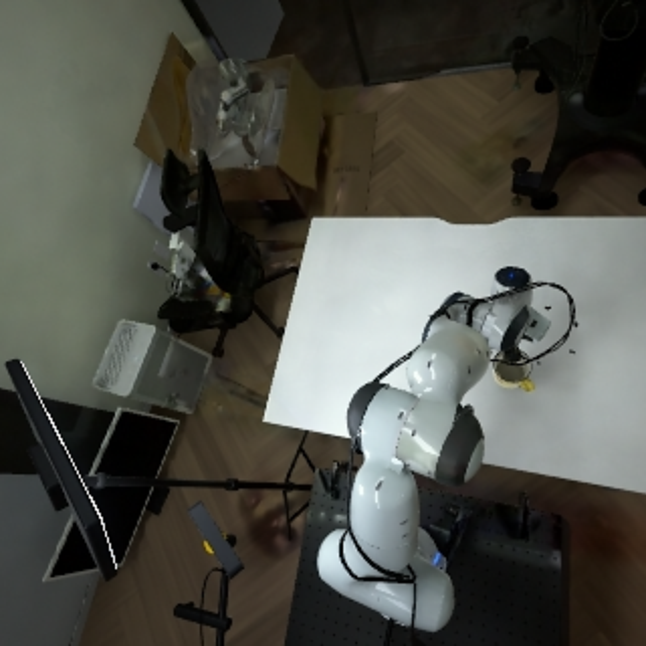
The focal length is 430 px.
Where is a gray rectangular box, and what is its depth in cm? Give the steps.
Pixel: (132, 356)
Edges: (105, 351), (203, 379)
Size in pixels = √((203 − 105)² + (379 − 351)²) = 102 px
Actual size ≈ 53.0 cm
Distance from the camera = focal length × actual size / size in pixels = 430 × 53.0 / 102 = 223.4 cm
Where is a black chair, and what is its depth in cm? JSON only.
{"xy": [231, 269], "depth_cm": 181.1}
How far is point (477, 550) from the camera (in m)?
1.09
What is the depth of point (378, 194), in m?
2.53
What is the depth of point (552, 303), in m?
1.31
